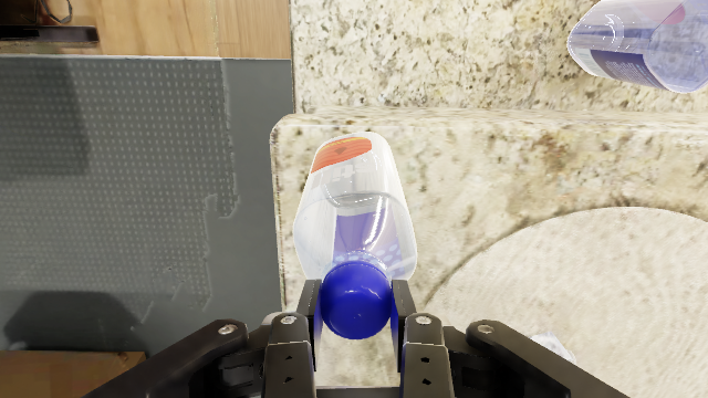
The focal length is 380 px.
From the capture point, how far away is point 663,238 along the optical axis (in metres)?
0.352

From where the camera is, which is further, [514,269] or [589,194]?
[514,269]

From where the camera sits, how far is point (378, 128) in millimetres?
320

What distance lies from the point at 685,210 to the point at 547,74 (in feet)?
0.596

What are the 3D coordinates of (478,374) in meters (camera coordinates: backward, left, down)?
(-0.119, -0.038, 0.054)

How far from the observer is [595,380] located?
9.4cm

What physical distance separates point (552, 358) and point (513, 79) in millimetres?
373

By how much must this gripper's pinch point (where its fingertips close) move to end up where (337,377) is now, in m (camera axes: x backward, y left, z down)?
(-0.264, 0.019, 0.157)

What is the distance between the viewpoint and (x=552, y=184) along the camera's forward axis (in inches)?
13.27

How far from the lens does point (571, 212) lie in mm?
348

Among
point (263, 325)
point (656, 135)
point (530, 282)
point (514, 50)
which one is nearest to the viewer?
point (263, 325)

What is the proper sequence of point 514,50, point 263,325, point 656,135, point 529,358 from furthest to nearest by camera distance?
point 514,50, point 656,135, point 263,325, point 529,358

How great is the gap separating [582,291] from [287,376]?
378mm

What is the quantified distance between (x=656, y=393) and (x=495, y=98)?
0.376 m

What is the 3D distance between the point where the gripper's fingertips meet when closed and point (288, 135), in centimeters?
18.9

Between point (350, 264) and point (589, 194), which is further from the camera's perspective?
point (589, 194)

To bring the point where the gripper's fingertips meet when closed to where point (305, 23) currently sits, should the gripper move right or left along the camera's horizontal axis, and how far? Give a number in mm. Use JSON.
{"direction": "left", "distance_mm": 50}

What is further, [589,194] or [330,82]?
[330,82]

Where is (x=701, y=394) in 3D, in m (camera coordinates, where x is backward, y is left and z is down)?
(-0.432, -0.390, 0.219)

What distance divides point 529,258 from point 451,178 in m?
0.111

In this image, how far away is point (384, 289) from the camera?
0.529 feet

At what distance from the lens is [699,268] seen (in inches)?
14.33

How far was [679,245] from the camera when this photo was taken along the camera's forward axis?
1.163 ft

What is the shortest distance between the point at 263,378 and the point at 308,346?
0.62 inches

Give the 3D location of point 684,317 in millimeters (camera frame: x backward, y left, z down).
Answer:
(-388, -333, 120)

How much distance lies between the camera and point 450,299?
1.257 feet

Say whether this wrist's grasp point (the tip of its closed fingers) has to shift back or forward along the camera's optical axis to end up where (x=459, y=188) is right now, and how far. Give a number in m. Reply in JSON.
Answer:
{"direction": "forward", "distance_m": 0.167}
